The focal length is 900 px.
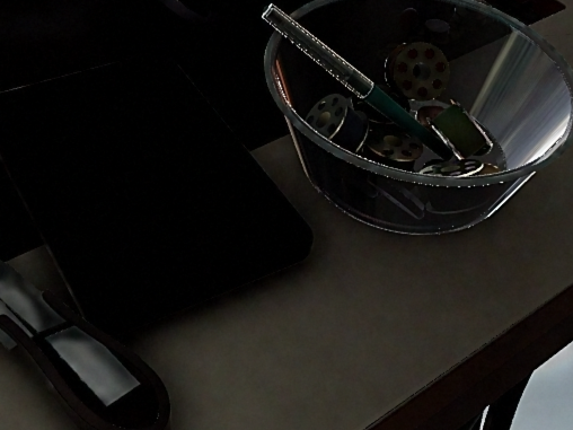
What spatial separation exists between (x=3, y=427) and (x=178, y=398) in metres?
0.042

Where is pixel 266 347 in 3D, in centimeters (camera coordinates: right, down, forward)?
(-0.5, 3.5, 24.8)

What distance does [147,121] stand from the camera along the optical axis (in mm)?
296

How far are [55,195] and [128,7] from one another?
11.7 centimetres

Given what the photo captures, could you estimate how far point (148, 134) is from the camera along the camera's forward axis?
29.2cm

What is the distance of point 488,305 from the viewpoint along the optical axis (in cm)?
26.4

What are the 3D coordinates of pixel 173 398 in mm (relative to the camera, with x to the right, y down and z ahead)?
(-29, 46, 235)

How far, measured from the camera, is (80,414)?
8.69 inches

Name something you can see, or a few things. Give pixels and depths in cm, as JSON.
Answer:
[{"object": "teal handled seam ripper", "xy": [423, 133], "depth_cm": 29.6}, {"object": "black phone", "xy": [70, 145], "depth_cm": 28.6}, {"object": "thread snips", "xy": [126, 405], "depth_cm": 22.8}]

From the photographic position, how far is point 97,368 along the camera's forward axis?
0.756 feet

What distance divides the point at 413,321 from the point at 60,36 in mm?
177

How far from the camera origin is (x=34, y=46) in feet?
1.096

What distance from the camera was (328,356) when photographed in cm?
24.8

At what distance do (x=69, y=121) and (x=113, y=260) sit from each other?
6.3cm

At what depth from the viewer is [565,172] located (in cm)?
30.7
